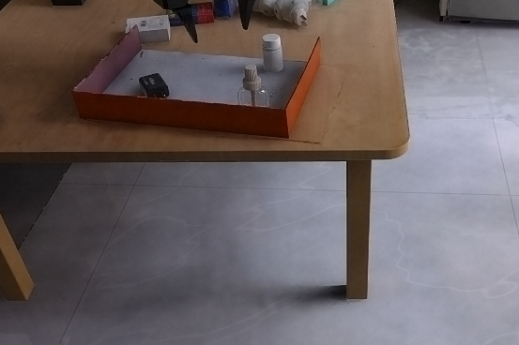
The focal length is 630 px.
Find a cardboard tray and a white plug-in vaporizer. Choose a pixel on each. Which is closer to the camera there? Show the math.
Cardboard tray: pixel (115, 86), depth ≈ 104.1 cm
White plug-in vaporizer: pixel (297, 7), depth ≈ 118.7 cm
Comparison: 104.1 < 118.7
Closer to the camera: cardboard tray
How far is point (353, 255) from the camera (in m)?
1.12
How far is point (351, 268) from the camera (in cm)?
113.8
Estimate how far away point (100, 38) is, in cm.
117.9
